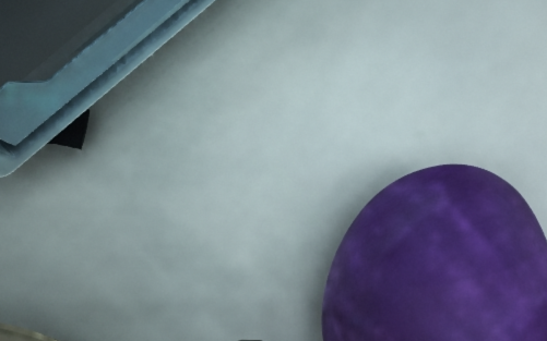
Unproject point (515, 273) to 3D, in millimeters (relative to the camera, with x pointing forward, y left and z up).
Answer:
(157, -61, -26)

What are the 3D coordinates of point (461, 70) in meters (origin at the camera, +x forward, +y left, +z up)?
(0.229, -0.069, 0.037)

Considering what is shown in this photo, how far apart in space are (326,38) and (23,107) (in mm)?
110

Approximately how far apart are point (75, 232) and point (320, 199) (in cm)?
8.8

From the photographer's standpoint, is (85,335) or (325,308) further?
(85,335)

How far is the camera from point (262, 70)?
0.769ft

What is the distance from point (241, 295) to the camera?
0.221m

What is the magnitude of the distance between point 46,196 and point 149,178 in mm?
38

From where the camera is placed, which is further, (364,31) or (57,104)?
(364,31)

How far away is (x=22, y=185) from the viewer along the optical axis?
234 millimetres

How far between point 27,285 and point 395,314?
0.137m

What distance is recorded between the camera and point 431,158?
22.4 centimetres

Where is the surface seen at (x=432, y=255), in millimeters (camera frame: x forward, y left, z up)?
(159, -41, -22)

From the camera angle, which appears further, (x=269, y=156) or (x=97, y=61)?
(x=269, y=156)

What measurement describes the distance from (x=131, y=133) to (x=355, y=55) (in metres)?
0.087

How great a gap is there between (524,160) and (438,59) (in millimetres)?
48

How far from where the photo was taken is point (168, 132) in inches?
9.18

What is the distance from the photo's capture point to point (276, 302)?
0.720 feet

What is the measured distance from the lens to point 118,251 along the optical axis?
0.227 metres

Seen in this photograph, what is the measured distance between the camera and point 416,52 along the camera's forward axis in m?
0.231

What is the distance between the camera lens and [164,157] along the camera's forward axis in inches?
9.12
